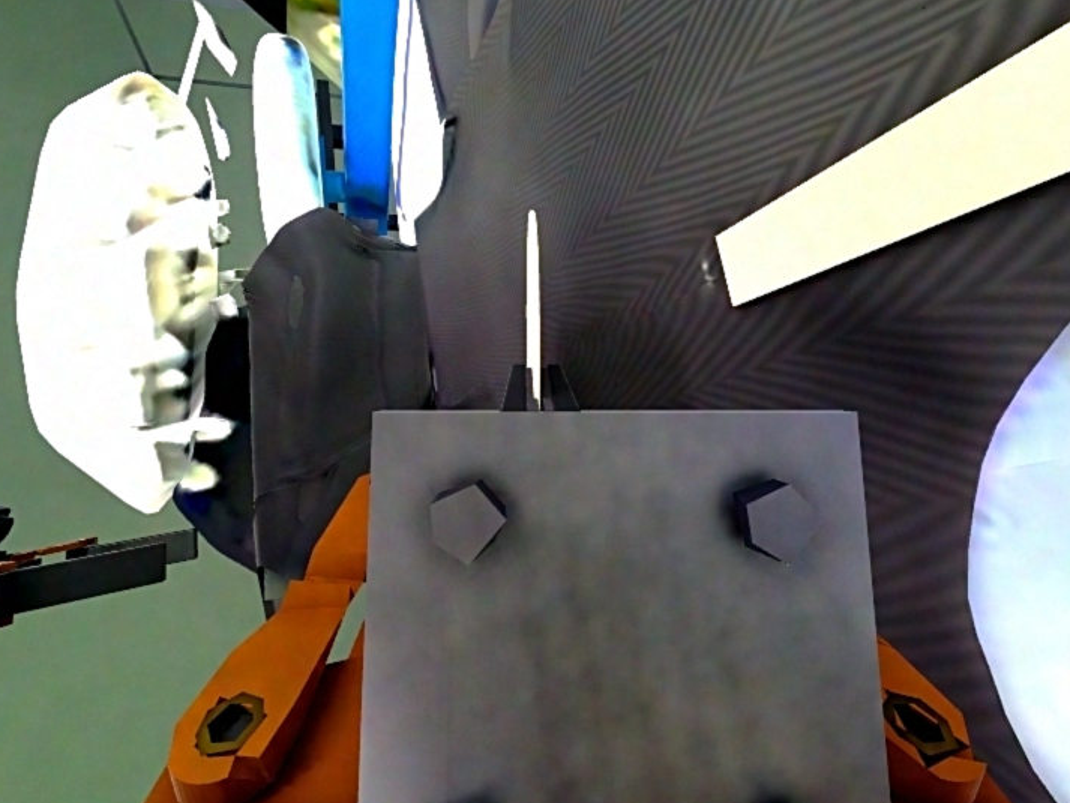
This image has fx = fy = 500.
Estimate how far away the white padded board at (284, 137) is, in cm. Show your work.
Actual size ≈ 8.3 cm
Edge pixels: (255, 139), (317, 135)
Size in the image = √((317 - 255)² + (139 - 135)²) = 62 px
Depth = focal length · actual size / size in the image = 500 · 8.3 / 62 = 66.9 cm
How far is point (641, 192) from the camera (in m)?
0.211
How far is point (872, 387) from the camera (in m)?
0.127
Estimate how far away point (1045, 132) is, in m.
0.093
